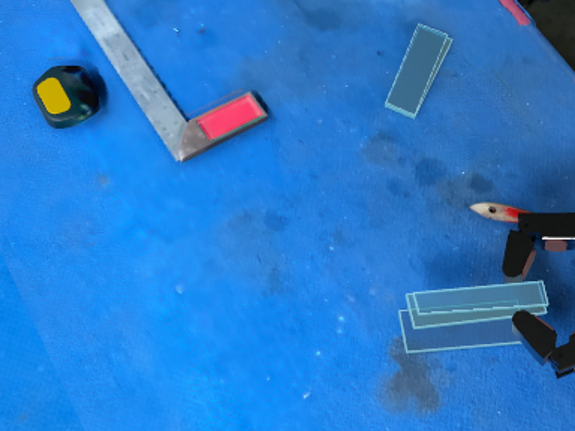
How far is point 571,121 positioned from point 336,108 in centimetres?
30.6

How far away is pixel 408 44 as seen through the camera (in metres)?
1.10

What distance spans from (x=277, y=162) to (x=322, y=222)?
0.316 feet

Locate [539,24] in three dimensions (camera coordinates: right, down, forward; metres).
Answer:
(0.654, -0.495, 2.128)

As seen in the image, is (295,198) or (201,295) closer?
(201,295)

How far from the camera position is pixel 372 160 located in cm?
102.0

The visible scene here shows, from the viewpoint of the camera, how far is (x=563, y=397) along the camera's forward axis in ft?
2.96

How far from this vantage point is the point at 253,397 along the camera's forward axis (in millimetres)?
880

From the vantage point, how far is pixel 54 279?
92.4 centimetres

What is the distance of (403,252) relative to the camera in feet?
3.17

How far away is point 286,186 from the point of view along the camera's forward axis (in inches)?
39.20

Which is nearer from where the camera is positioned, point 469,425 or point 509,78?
point 469,425

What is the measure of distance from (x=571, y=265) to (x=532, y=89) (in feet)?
0.83

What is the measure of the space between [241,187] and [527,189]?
1.160ft

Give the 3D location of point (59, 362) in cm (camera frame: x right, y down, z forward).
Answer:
(-24.6, 15.9, 88.3)

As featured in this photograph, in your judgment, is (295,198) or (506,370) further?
(295,198)

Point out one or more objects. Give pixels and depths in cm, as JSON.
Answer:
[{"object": "red handled brush", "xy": [508, 213], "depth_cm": 99.1}]

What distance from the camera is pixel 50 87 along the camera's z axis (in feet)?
3.31
